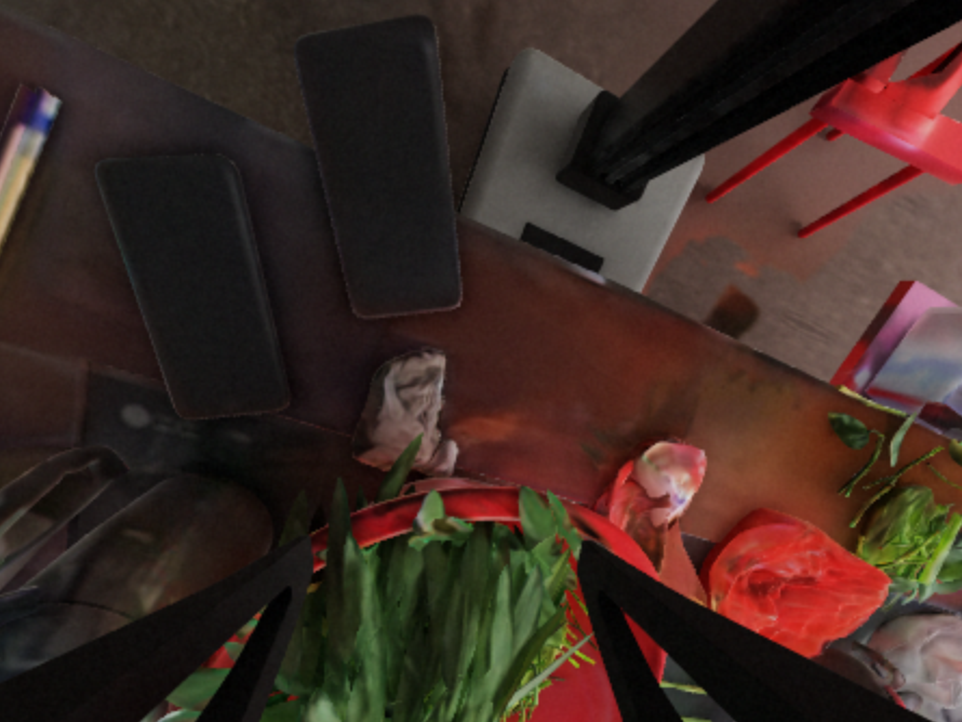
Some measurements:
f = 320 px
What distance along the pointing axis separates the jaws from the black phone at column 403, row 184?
Close to 15.7 centimetres.

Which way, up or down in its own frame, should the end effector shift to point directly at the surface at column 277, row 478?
In the gripper's own frame, pointing straight at the surface at column 277, row 478 requires the gripper to move down.

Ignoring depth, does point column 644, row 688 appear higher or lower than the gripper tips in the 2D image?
Point column 644, row 688 is lower in the 2D image.

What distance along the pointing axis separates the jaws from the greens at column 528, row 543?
Close to 5.5 centimetres.

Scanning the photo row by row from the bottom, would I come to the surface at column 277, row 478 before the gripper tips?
No.

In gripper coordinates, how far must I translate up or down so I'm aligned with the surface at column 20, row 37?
The TCP, moving up or down in the gripper's frame to center on the surface at column 20, row 37, needs to go 21.8 centimetres up.

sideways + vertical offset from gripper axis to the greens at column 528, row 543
Move 4.3 centimetres to the right and 4.6 centimetres down.

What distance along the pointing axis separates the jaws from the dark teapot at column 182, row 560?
Close to 7.5 centimetres.

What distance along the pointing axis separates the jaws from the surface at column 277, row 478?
Close to 16.1 centimetres.

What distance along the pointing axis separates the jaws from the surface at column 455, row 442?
Close to 16.4 centimetres.

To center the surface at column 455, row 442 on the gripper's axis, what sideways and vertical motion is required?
Aligning the claw with the surface at column 455, row 442 in the gripper's frame takes 0.5 centimetres to the right and 3.6 centimetres down.

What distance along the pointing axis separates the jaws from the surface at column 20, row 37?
Close to 14.8 centimetres.

